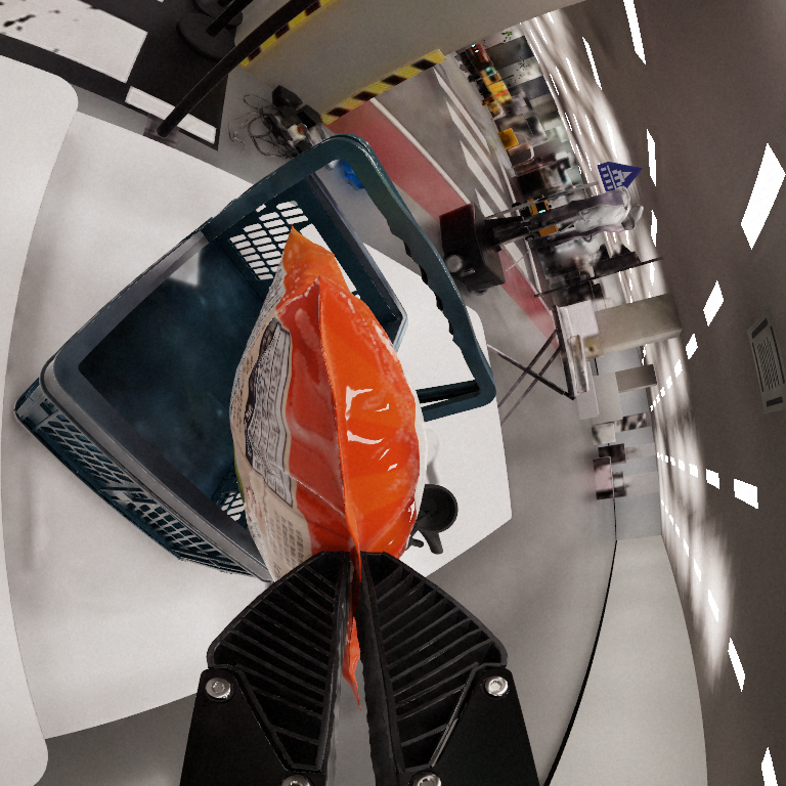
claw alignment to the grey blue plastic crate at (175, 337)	Left by 163 millimeters, then up by 9 millimeters
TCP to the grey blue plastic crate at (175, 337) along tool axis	295 millimeters
